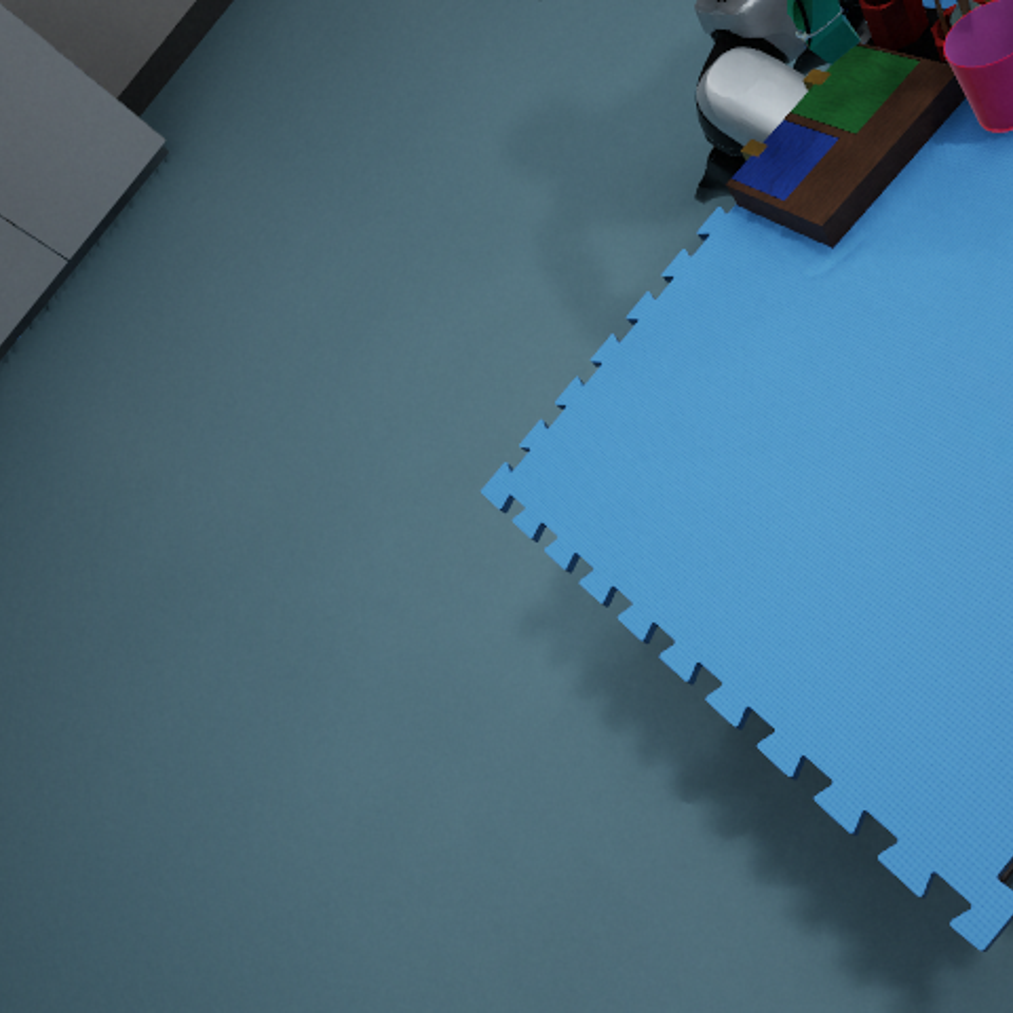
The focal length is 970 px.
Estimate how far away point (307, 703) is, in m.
1.55
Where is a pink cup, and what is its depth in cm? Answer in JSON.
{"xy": [990, 77], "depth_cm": 79.0}
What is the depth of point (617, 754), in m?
1.21
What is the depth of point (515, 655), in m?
1.37
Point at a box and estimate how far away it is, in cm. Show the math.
Pixel: (784, 180)
Endpoints: (770, 219), (913, 55)
Apparent size = √((913 - 770)² + (219 - 55)²) = 218 px
Real size ≈ 19.6 cm
Depth = focal length × real size / apparent size = 970 × 19.6 / 218 = 87.2 cm
